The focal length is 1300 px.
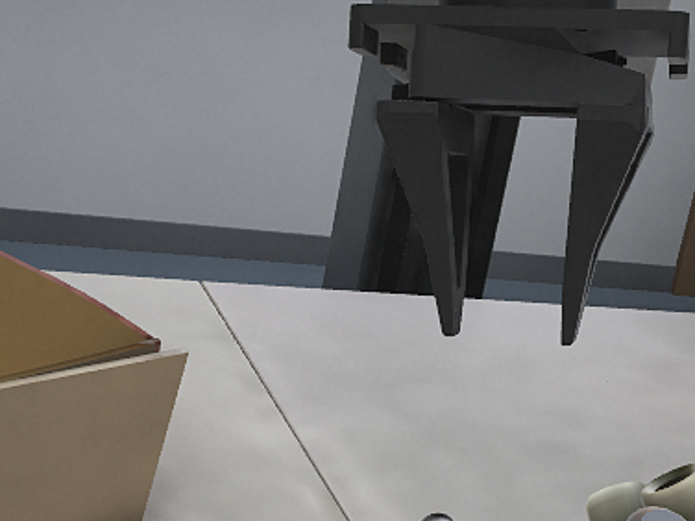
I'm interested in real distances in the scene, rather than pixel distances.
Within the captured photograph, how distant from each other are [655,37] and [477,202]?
0.576 m

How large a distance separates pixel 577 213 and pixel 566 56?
0.153 ft

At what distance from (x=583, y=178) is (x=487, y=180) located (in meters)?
0.569

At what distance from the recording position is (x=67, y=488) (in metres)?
0.428

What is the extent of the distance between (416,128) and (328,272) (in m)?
0.661

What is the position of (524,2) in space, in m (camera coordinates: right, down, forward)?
(0.053, -0.077, 0.386)

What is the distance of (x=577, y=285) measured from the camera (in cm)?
39.8

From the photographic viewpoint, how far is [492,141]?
0.946m

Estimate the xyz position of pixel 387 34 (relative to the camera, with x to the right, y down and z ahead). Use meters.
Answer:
(0.013, -0.072, 0.417)

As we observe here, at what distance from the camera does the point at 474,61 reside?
0.386m

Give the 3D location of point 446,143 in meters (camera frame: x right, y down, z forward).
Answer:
(0.031, -0.036, 0.401)

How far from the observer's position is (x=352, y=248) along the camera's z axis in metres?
0.993

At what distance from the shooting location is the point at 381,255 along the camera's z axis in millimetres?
952

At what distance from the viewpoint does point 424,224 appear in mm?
403

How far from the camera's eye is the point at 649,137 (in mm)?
417

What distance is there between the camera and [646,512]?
0.217 m
